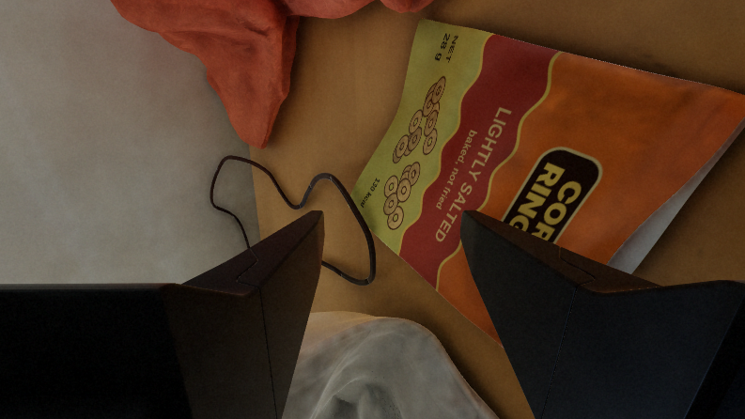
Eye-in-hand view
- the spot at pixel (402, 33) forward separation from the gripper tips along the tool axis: 4 in
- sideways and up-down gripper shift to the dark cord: 0 in to the left / 3 in down
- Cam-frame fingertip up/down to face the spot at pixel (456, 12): up
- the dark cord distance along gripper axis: 3 in
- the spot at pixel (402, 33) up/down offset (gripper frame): 3 in up
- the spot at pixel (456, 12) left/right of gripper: right
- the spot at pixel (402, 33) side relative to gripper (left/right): right
